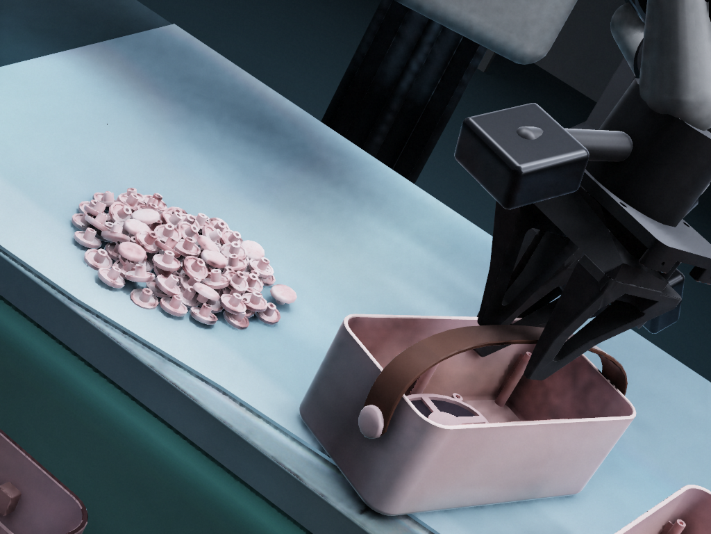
Input: Depth reading at the brown strap at <464, 339>? In centimetres, please. Reply in plain English.
Output: Measured from the camera, the brown strap at <464, 339> is 66.1 cm away.
Input: The pink disc at <98, 261> is less than 100 cm from camera, true? Answer yes or no.
Output: Yes
Input: Estimate the true distance between the surface at <330, 167> and the pink disc at <98, 261>. In centimetres, please. Reply in plain English.
Output: The vector from the surface at <330, 167> to the pink disc at <98, 261> has a length of 30.4 cm.
Input: Report the point-to-point distance between the brown strap at <464, 339> and the surface at <678, 470>. In centimetres, please. Reply in plain English.
Output: A string stretched from the brown strap at <464, 339> to the surface at <678, 470> would measure 26.0 cm.
Input: How far are the surface at <247, 380> and the surface at <167, 156> from each other? In centimetres, please. Reply in plain English.
Output: As the crow flies, the surface at <247, 380> to the surface at <167, 156> is 23.9 cm.
Input: Along the optical axis, what's the offset from the surface at <247, 380> to the surface at <167, 156>? In centimetres, please. Reply in plain English.
Output: The distance from the camera to the surface at <167, 156> exceeds that to the surface at <247, 380> by 18.8 cm.
Input: What's the camera depth reading for the surface at <264, 404>? In centimetres, please. Reply in plain English.
Output: In camera coordinates, the surface at <264, 404> has a depth of 70.5 cm.
Input: delta depth the surface at <330, 167> vs the surface at <486, 412>? In centimetres, please. Reply in plain English.
Output: The surface at <330, 167> is more remote from the camera than the surface at <486, 412> by 21.8 cm.
